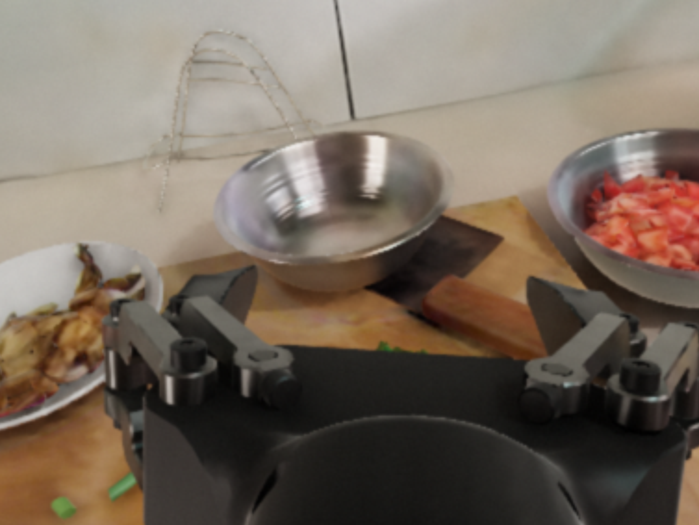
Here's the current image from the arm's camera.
Question: From where this photo was taken, how far away is the surface at (216, 208)? (Unit: centimeters) A rough figure will do.
Answer: Roughly 49 cm.

Question: Taking the surface at (388, 262) as the closer one, how much farther is the steel bowl at (360, 201)? (Unit: centimeters) A rough figure will do.
Answer: Roughly 10 cm.

Question: Is the surface at (182, 15) located more distant from the camera compared to the surface at (286, 329)?
Answer: Yes.

Question: how far away is the steel bowl at (360, 201) from the surface at (188, 119)
(Unit: centimeters) A rough figure will do.
Answer: Roughly 27 cm.

Question: Work out how far the surface at (188, 119) is from the camera's viewpoint. (Unit: centimeters) A rough figure will do.
Answer: Roughly 74 cm.

Question: Guess how far the surface at (395, 459) is from the lens. (Unit: centimeters) A rough figure will do.
Answer: Roughly 9 cm.

Question: Compute the depth of the surface at (134, 177) in camera coordinates. (Unit: centimeters) A rough figure will do.
Answer: Roughly 72 cm.

